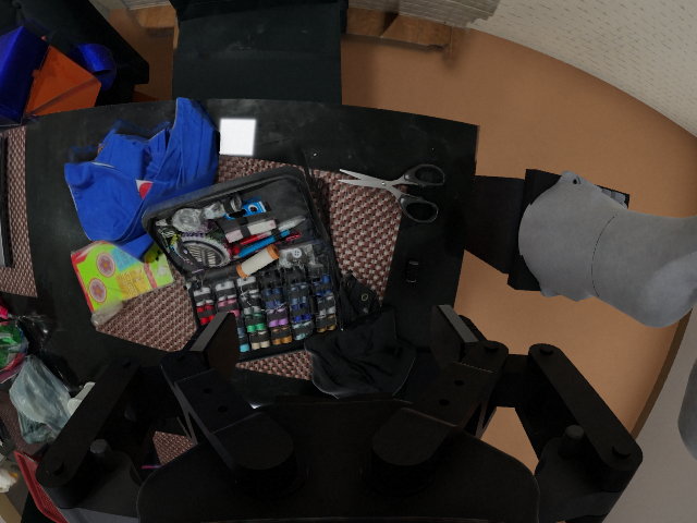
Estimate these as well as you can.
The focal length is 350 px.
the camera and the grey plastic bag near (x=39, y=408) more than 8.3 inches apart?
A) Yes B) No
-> A) Yes
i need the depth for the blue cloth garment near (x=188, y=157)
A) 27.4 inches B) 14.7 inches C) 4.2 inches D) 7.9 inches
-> B) 14.7 inches
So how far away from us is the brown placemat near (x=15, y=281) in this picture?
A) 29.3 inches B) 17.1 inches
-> B) 17.1 inches
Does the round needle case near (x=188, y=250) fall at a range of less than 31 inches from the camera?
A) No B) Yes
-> B) Yes
